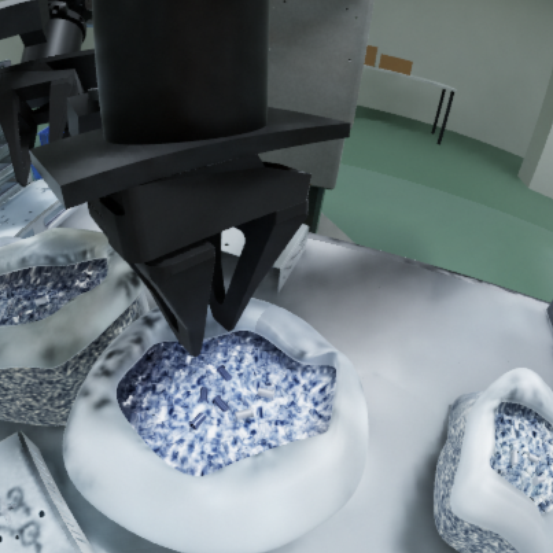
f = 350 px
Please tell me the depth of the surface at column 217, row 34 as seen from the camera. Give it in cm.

7.7 centimeters.

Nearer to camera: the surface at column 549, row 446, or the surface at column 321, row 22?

The surface at column 549, row 446.

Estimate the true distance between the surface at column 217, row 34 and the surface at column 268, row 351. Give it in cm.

15.2 centimeters.

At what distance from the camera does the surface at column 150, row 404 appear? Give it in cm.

15.3 centimeters.

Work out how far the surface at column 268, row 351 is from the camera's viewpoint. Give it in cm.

18.7 centimeters.

